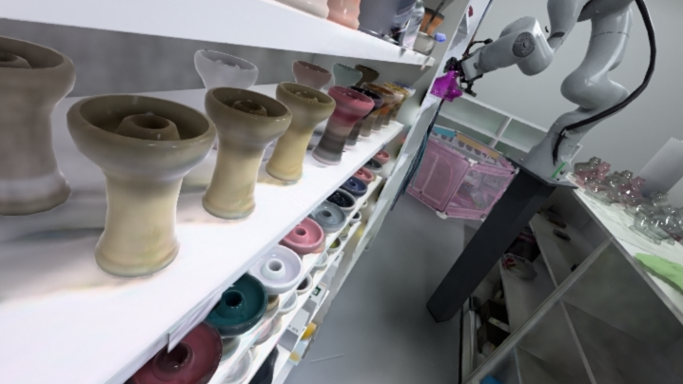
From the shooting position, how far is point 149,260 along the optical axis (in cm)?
17.3

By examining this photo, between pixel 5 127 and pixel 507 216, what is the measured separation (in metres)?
1.452

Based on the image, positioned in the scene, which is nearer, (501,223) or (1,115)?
(1,115)

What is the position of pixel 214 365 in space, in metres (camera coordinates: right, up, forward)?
(-0.093, -0.128, 0.221)

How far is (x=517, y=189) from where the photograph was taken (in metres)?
1.240

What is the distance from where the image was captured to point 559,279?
104.9 cm

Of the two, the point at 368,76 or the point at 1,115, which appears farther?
the point at 368,76

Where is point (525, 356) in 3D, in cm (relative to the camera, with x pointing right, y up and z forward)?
(68.2, -60.8, 106.6)

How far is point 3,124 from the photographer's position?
0.157 meters

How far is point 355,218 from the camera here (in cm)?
74.4

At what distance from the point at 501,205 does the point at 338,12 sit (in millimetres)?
1336

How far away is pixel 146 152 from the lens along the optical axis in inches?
4.99

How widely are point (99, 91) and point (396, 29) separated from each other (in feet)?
1.117

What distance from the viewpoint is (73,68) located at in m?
0.168

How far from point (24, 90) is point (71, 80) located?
0.082 feet

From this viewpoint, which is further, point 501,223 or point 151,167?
point 501,223

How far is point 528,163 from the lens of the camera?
116.1 centimetres
